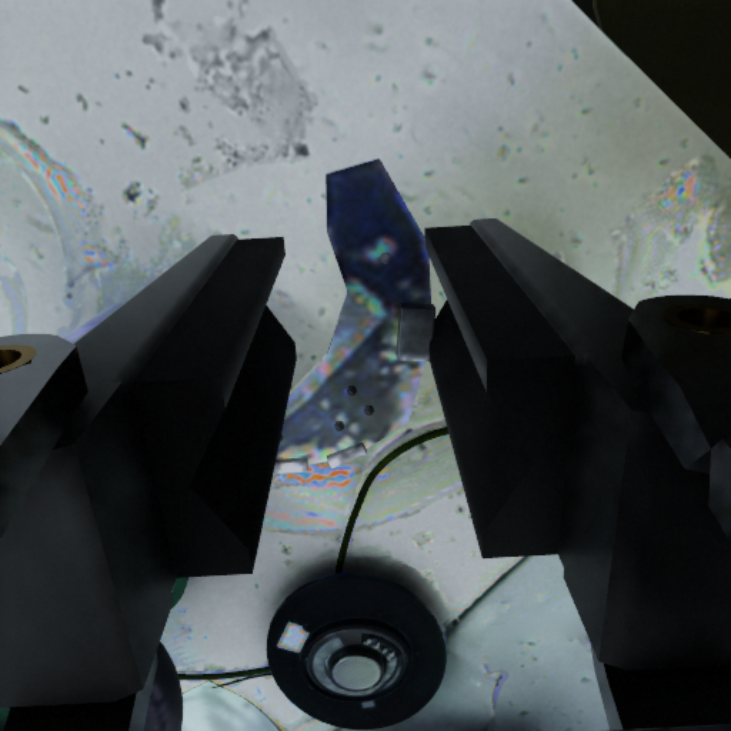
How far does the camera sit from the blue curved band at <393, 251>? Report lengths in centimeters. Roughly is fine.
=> 10 cm
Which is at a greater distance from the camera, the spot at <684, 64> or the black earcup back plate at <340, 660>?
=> The spot at <684, 64>
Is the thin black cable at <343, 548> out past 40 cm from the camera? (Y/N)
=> N
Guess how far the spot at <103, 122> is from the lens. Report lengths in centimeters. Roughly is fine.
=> 19 cm
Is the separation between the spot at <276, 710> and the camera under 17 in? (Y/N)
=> Y
